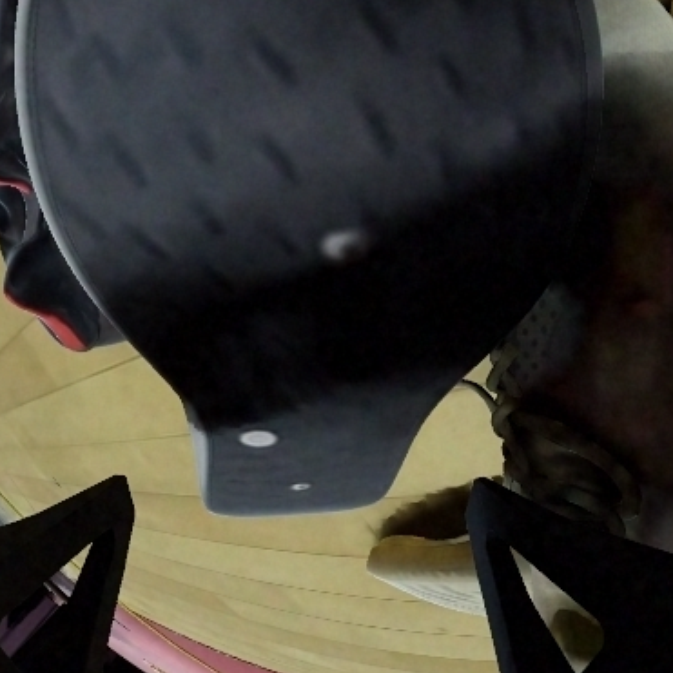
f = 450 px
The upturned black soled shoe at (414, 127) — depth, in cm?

5.9 centimeters

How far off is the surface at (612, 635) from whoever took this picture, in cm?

5.1 centimeters

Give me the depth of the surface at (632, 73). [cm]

6.2 centimeters

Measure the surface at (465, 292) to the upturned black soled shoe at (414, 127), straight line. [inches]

1.5 inches

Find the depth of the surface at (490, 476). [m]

0.201 meters

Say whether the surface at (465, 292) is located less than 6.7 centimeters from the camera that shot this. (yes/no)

No

